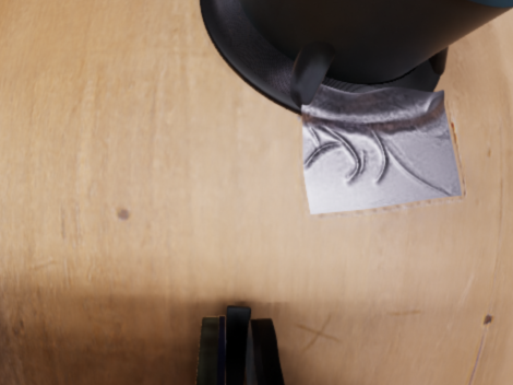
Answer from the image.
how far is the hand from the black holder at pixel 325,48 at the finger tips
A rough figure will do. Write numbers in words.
Four inches
